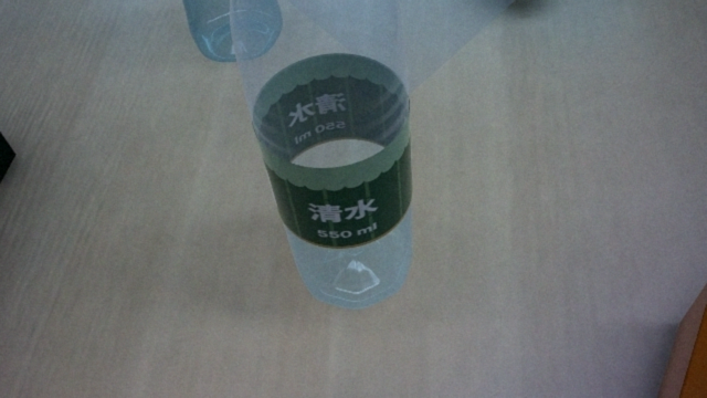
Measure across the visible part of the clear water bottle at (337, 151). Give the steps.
Physical span ≈ 6.1 cm
Endpoints: (261, 157), (410, 146)
Span in the image = sqrt((410 - 261)^2 + (157 - 146)^2) = 149 px
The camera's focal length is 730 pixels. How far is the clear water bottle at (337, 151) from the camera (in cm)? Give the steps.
Distance = focal length * physical span / span in the image = 730 * 6.1 / 149 = 29.9 cm
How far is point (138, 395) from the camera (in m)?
0.36
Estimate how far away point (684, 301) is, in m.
0.36
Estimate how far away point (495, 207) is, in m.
0.41
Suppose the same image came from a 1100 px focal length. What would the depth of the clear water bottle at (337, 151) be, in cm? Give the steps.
Distance = focal length * physical span / span in the image = 1100 * 6.1 / 149 = 45.0 cm
